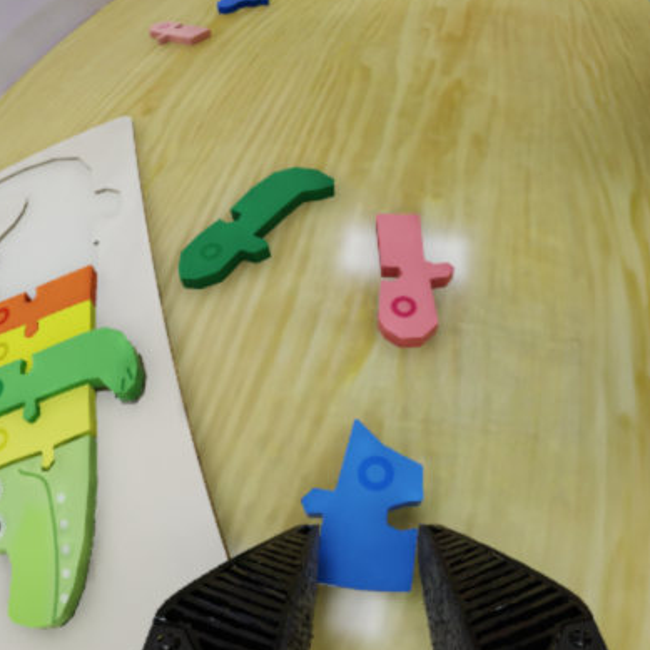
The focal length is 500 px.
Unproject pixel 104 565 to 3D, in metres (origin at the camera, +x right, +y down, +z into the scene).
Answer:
(-0.078, 0.080, 0.147)

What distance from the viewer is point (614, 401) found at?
174 millimetres

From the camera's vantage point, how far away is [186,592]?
87 mm

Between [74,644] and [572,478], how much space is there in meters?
0.187

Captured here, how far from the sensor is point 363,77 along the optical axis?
0.997 feet

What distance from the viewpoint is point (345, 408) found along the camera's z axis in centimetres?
18.0

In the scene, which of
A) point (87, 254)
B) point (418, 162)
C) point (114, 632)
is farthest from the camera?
point (418, 162)

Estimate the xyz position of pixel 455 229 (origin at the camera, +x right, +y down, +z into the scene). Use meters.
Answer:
(0.060, -0.045, 0.224)

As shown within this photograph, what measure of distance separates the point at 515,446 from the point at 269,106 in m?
0.240

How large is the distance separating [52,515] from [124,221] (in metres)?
0.144

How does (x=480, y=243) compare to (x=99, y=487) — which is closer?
(x=99, y=487)

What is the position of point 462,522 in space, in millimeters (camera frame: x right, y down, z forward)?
(46, 66, 154)

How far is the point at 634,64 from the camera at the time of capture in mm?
331

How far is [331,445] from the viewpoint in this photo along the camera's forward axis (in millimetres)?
172

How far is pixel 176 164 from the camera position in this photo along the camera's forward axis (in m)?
0.265

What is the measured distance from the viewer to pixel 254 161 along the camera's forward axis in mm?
260

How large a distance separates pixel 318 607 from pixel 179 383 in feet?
0.318

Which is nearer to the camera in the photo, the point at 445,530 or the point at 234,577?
the point at 234,577

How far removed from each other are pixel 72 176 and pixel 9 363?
0.440 feet

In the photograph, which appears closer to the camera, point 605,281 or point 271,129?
point 605,281

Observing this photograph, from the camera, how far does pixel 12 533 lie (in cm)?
14.6

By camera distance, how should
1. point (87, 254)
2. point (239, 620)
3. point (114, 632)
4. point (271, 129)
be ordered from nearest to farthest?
point (239, 620), point (114, 632), point (87, 254), point (271, 129)

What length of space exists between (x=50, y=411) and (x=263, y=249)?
11.1 cm
